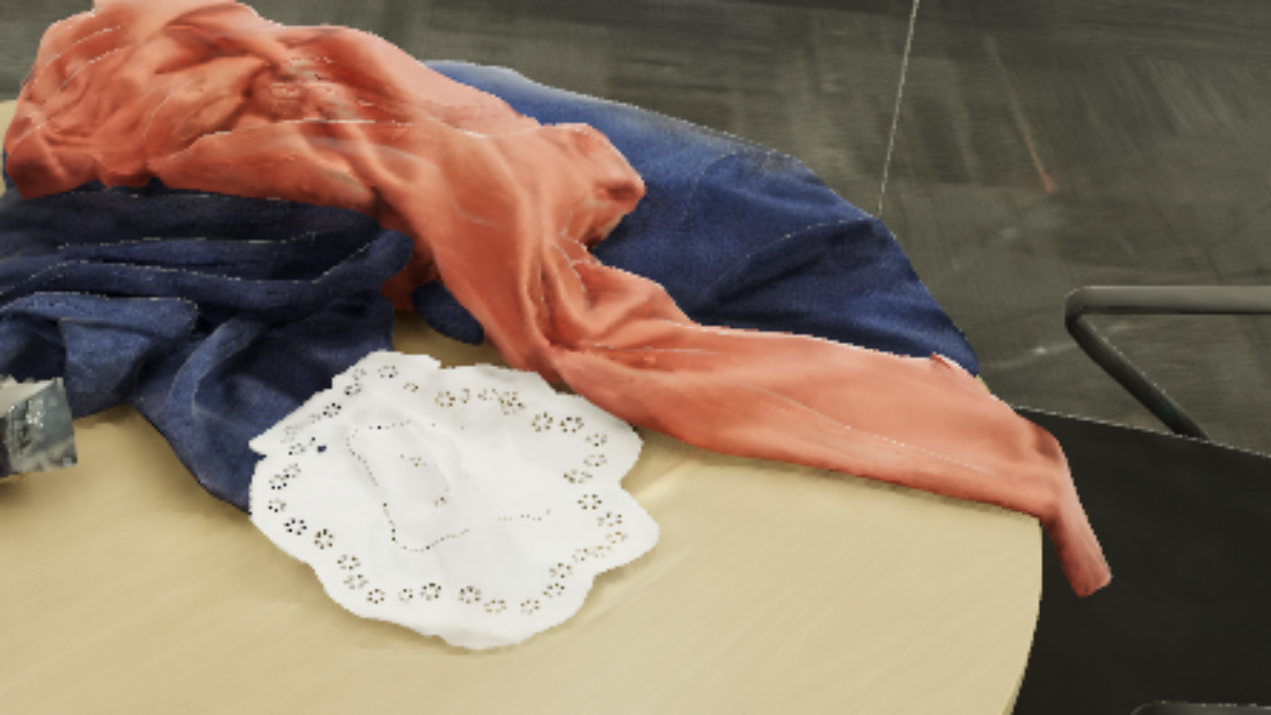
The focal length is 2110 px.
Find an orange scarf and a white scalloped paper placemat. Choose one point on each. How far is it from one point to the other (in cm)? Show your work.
Orange scarf: pixel (717, 390), depth ≈ 128.7 cm
White scalloped paper placemat: pixel (344, 496), depth ≈ 117.2 cm
Offset across the image ≈ 20.9 cm
Depth offset = 128.7 - 117.2 = 11.5 cm
Distance = √(offset across the image² + depth offset²) = √(20.9² + 11.5²) = 23.9 cm
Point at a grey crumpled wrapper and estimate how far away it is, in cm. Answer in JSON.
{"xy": [41, 421], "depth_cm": 115.8}
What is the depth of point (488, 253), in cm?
132.6
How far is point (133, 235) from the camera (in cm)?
135.5
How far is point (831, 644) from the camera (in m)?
1.14
